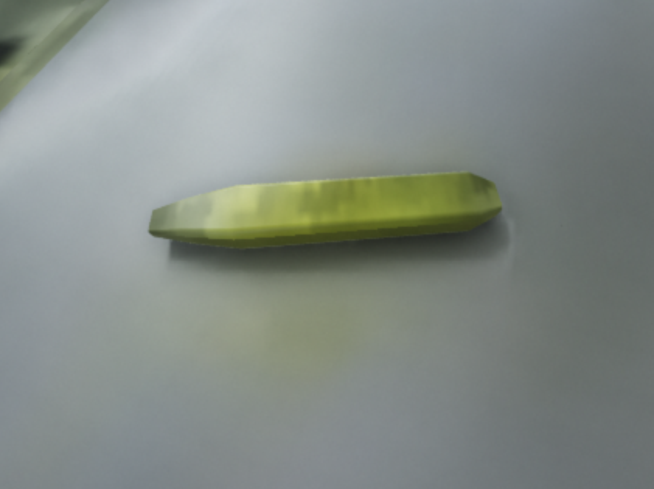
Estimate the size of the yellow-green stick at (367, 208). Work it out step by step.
Physical size ≈ 12.1 cm
Edges: (149, 222), (500, 200)
Apparent size = √((500 - 149)² + (222 - 200)²) = 352 px
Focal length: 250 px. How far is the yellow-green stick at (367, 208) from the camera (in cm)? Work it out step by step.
Distance from the camera = focal length · physical size / apparent size = 250 · 12.1 / 352 = 8.6 cm
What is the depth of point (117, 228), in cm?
10.2
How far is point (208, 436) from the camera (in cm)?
7.5
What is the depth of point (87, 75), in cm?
13.8
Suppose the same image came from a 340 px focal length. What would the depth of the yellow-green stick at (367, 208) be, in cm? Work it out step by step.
Distance from the camera = focal length · physical size / apparent size = 340 · 12.1 / 352 = 11.7 cm
